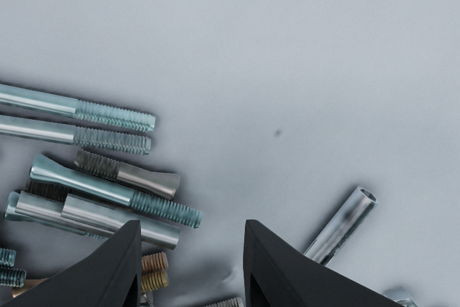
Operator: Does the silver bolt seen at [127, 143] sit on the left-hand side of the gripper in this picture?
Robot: Yes
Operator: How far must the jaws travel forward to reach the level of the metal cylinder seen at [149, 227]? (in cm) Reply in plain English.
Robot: 5.7 cm from the fingertips.
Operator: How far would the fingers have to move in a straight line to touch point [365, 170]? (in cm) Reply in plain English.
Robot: About 10.9 cm straight-line.
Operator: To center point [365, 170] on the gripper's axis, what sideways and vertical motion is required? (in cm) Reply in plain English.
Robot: It's 7.0 cm right and 2.4 cm down in the gripper's frame.
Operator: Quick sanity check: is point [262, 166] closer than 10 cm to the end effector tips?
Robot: Yes
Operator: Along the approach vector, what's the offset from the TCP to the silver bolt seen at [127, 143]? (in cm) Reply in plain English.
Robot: Something like 6.9 cm.
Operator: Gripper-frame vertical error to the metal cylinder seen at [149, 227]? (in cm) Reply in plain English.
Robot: It's 3.5 cm down in the gripper's frame.
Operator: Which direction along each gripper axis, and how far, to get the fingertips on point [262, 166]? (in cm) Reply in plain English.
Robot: Measured from the fingertips in the gripper's frame, point [262, 166] lies 2.9 cm right, 2.1 cm down and 7.8 cm forward.
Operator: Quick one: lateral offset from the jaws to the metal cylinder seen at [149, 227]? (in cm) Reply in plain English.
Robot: Approximately 1.5 cm left.
